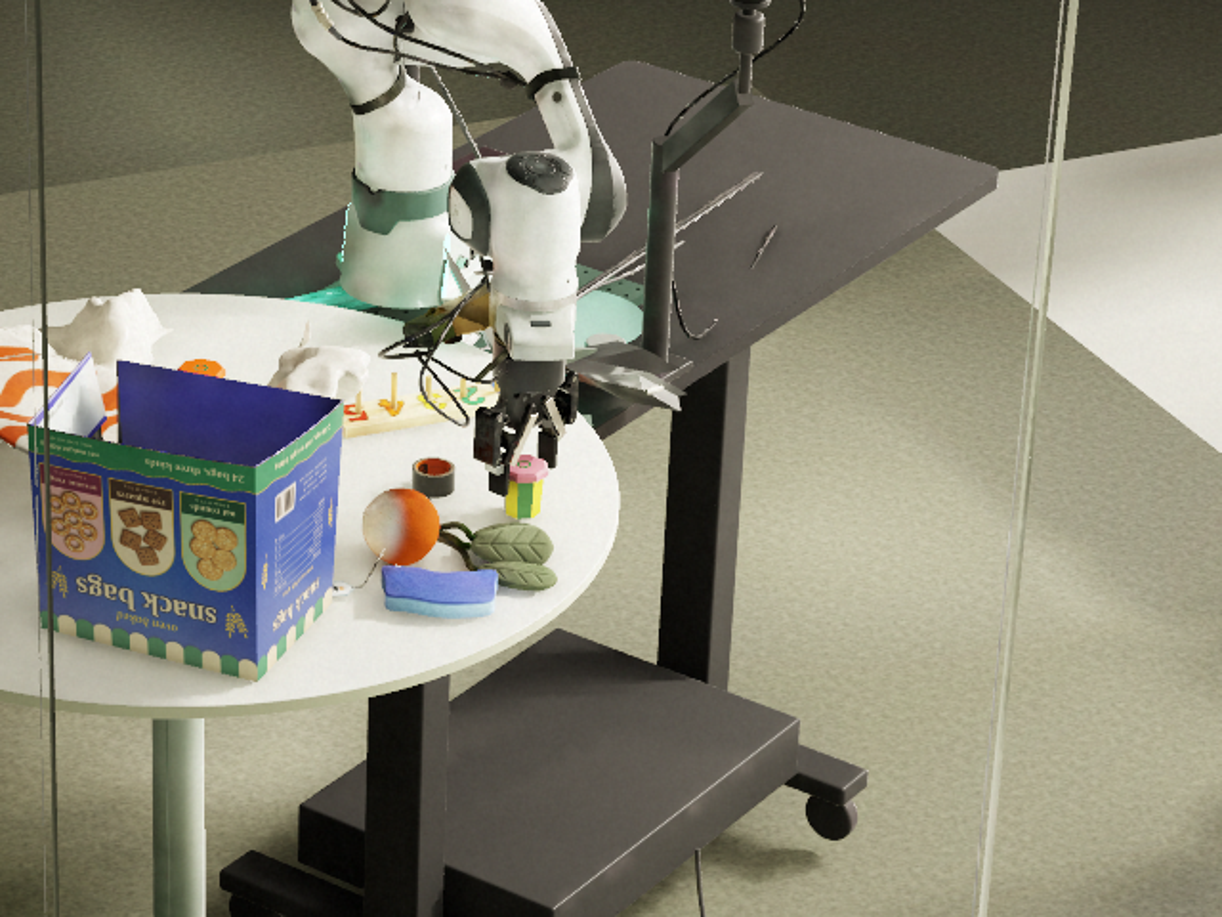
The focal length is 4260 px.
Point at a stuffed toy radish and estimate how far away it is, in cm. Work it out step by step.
Pixel: (527, 547)
Edges: (366, 541), (549, 538)
Span in pixels = √((549 - 366)² + (541 - 538)²) = 183 px
True span ≈ 18.9 cm
Depth = focal length × true span / span in pixels = 4260 × 18.9 / 183 = 440.0 cm
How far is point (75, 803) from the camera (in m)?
5.877
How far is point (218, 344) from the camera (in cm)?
475.1
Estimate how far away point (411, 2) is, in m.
4.378
